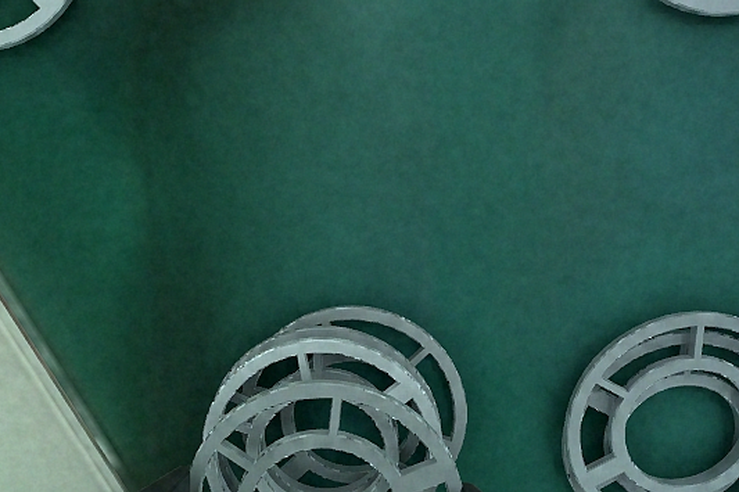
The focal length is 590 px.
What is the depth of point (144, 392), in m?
0.140
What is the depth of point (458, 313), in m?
0.133
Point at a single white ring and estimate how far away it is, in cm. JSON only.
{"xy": [43, 18], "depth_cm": 11.8}
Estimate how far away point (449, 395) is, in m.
0.138
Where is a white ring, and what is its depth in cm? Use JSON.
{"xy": [433, 442], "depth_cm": 10.5}
